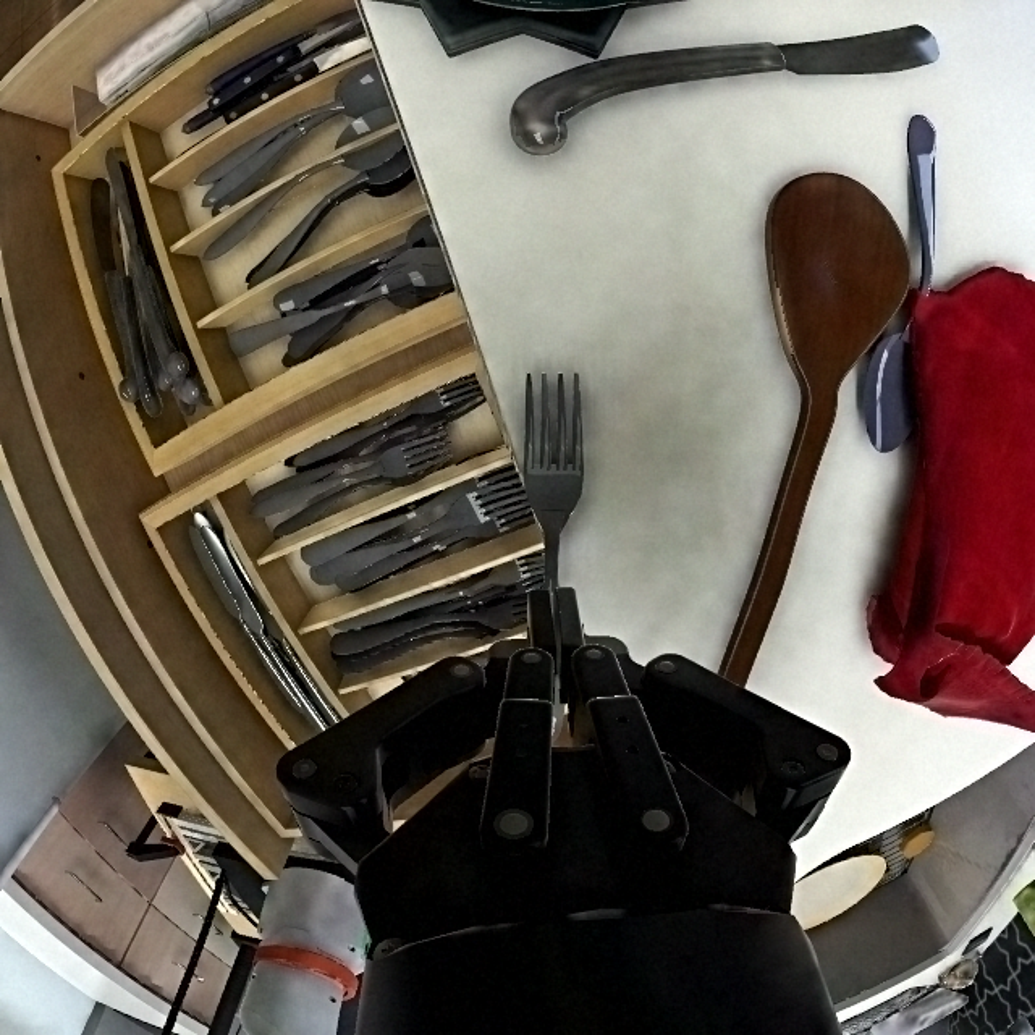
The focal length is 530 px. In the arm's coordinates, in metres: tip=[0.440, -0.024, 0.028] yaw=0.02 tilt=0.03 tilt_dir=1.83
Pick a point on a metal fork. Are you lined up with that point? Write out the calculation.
Metal fork: at (545, 484)
Going straight down, the gripper lands at: (549, 586)
Gap right in the picture ≈ -0.001 m
Gap up in the picture ≈ 0.036 m
Picture right, in the arm's axes = (cos(yaw), sin(yaw)) = (cos(0.02), sin(0.02)) = (1.000, 0.020)
Picture up, in the arm's axes = (-sin(yaw), cos(yaw)) = (-0.020, 1.000)
Move = gap right · picture right + gap up · picture up = -0.001 · (1.000, 0.020) + 0.036 · (-0.020, 1.000) = (-0.002, 0.036) m
New position = tip + move = (0.440, -0.024) + (-0.002, 0.036) = (0.438, 0.012) m
Distance to move = √((-0.002)² + 0.036²) = 0.036 m
Lined up (within 0.02 m)? 0.036 ≥ 0.02, so no
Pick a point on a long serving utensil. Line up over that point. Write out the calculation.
Long serving utensil: at (862, 52)
Going straight down, the gripper lands at: (549, 586)
Gap right in the picture ≈ 0.138 m
Gap up in the picture ≈ 0.239 m
Picture right, in the arm's axes = (cos(yaw), sin(yaw)) = (cos(0.02), sin(0.02)) = (1.000, 0.020)
Picture up, in the arm's axes = (-sin(yaw), cos(yaw)) = (-0.020, 1.000)
Move = gap right · picture right + gap up · picture up = 0.138 · (1.000, 0.020) + 0.239 · (-0.020, 1.000) = (0.133, 0.242) m
New position = tip + move = (0.440, -0.024) + (0.133, 0.242) = (0.573, 0.218) m
Distance to move = √(0.133² + 0.242²) = 0.276 m
Lined up already (within 0.02 m)? 0.276 ≥ 0.02, so no
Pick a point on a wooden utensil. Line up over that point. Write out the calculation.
Wooden utensil: at (812, 230)
Going straight down, the gripper lands at: (549, 586)
Gap right in the picture ≈ 0.100 m
Gap up in the picture ≈ 0.142 m
Picture right, in the arm's axes = (cos(yaw), sin(yaw)) = (cos(0.02), sin(0.02)) = (1.000, 0.020)
Picture up, in the arm's axes = (-sin(yaw), cos(yaw)) = (-0.020, 1.000)
Move = gap right · picture right + gap up · picture up = 0.100 · (1.000, 0.020) + 0.142 · (-0.020, 1.000) = (0.097, 0.144) m
New position = tip + move = (0.440, -0.024) + (0.097, 0.144) = (0.537, 0.120) m
Distance to move = √(0.097² + 0.144²) = 0.174 m
Lined up already (within 0.02 m)? 0.174 ≥ 0.02, so no
